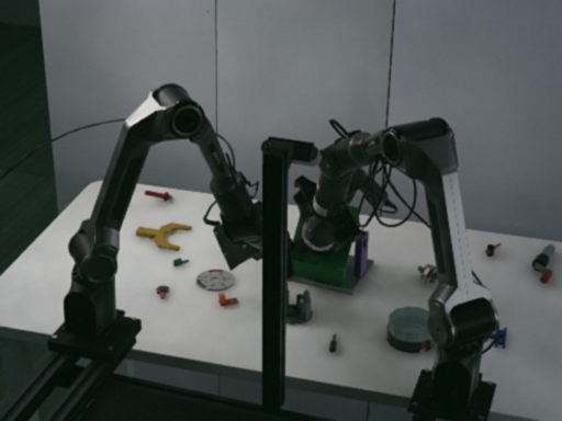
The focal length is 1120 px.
depth reading for the dial @ (225, 284) - 2.16 m
the surface at (166, 158) observed depth - 2.61 m
depth at the surface at (89, 321) - 1.85 m
farther object (the surface at (148, 184) | the surface at (8, 351)) - the surface at (148, 184)
camera depth of the surface at (144, 331) - 2.02 m
the surface at (409, 393) camera depth - 1.87 m
depth reading for the surface at (560, 343) - 2.00 m
the surface at (89, 321) distance from the dial @ (225, 284) - 0.38 m
